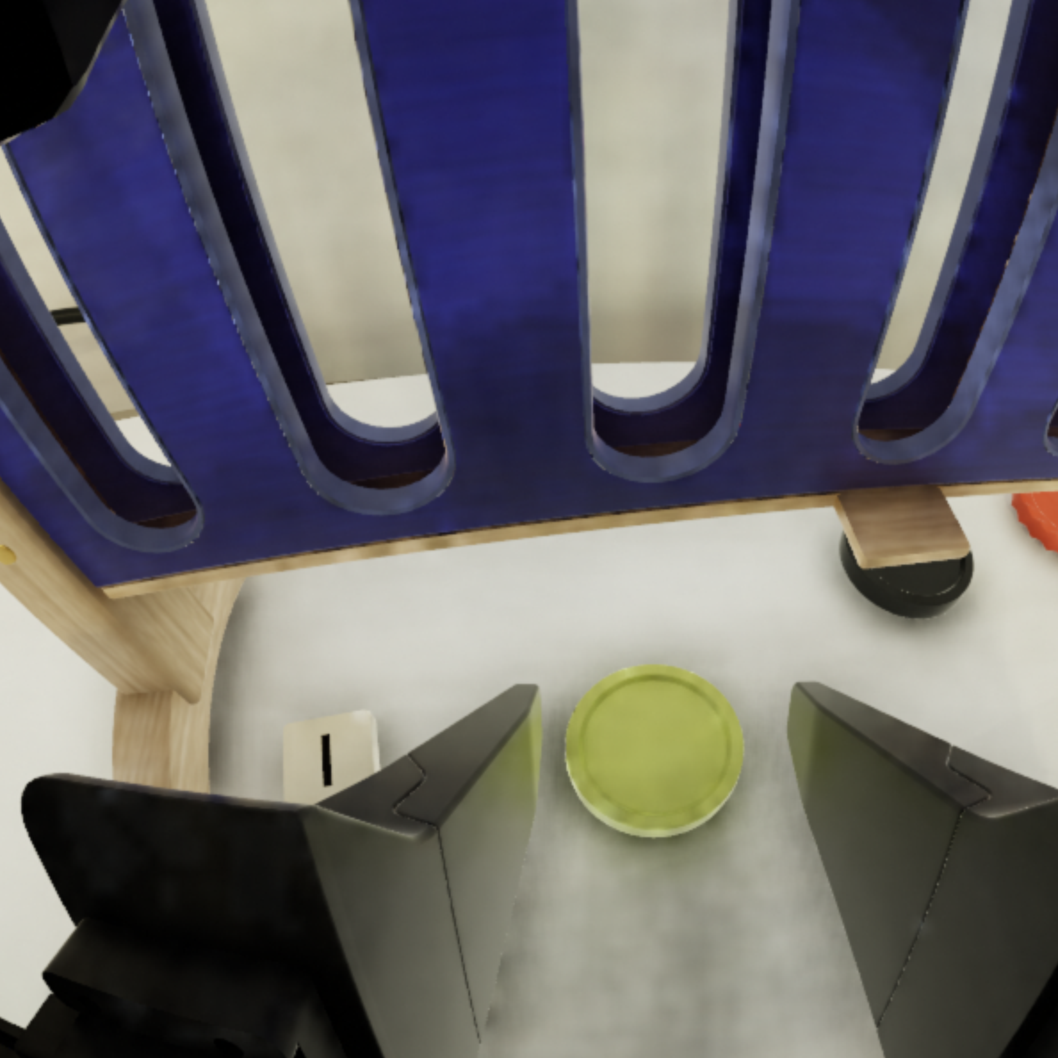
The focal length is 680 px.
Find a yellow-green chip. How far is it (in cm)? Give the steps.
Location: (654, 759)
Edges: (565, 750), (744, 750)
Span in the image = 744 − 565 = 179 px
Actual span ≈ 3.2 cm
Distance = focal length × actual span ÷ span in the image = 680 × 3.2 ÷ 179 = 12.2 cm
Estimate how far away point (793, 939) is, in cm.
10.5
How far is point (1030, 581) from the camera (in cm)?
14.3
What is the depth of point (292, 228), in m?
0.202
